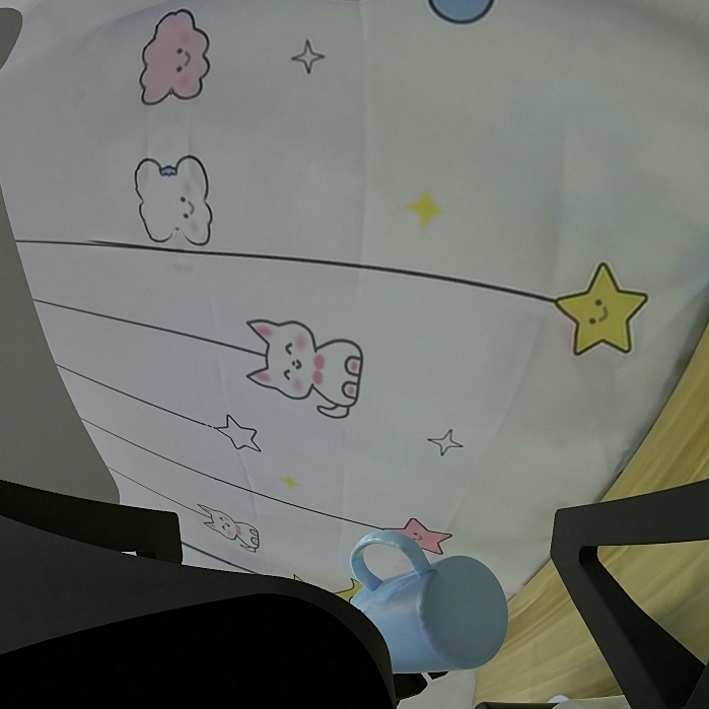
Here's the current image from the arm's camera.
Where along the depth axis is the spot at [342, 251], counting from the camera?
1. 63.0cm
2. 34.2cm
2. 34.2cm
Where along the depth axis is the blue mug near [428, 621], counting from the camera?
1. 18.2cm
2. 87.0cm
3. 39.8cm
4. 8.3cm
1. 18.2cm
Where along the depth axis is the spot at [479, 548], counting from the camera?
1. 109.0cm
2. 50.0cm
2. 50.0cm
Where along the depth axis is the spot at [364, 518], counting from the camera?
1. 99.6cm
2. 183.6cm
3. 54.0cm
3. 54.0cm
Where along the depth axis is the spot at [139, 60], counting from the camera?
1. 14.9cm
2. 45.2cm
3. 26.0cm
3. 26.0cm
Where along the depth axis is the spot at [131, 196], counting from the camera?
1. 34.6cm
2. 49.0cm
1. 34.6cm
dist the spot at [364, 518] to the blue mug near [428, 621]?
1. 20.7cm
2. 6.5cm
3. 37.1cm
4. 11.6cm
3. 37.1cm
